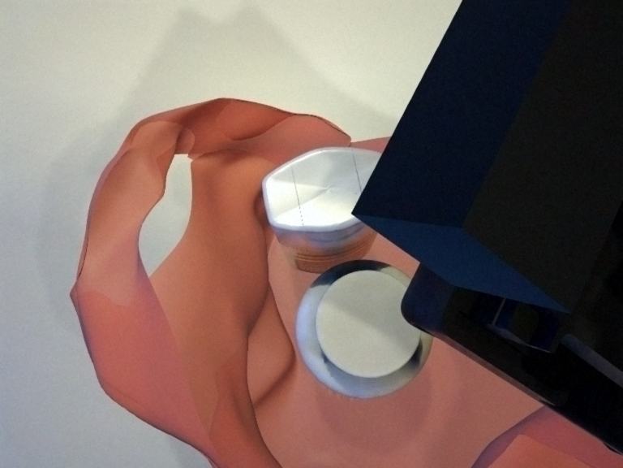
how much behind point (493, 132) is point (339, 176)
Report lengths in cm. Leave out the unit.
14.8

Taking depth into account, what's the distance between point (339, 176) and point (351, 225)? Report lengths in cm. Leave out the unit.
1.8

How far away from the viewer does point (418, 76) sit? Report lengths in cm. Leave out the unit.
37.0

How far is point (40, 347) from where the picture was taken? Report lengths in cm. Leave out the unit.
34.5

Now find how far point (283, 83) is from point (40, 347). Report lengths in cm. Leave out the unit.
19.1

